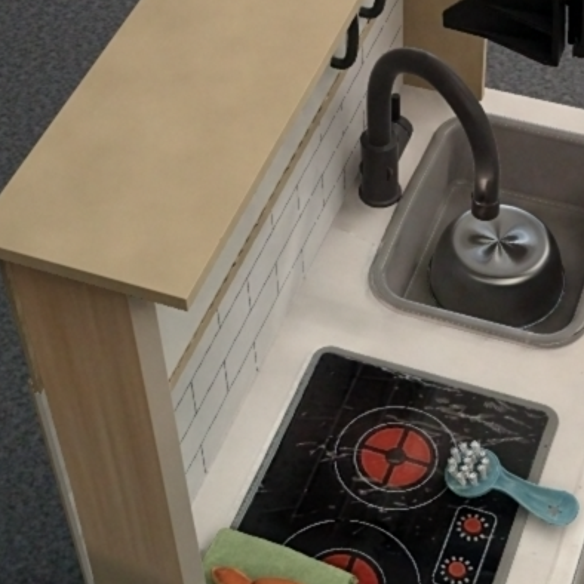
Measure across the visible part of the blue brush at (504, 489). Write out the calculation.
Actual span ≈ 9.3 cm
Endpoints: (450, 458), (567, 524)
Span in pixels = √((567 − 450)² + (524 − 458)²) = 134 px
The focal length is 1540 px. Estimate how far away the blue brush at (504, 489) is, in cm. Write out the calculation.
Distance from the camera = focal length × actual span ÷ span in pixels = 1540 × 9.3 ÷ 134 = 106.9 cm
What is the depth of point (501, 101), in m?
1.406
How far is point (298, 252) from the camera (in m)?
1.234
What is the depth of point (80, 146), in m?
0.763
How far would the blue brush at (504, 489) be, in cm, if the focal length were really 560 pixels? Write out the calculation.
Distance from the camera = focal length × actual span ÷ span in pixels = 560 × 9.3 ÷ 134 = 38.9 cm
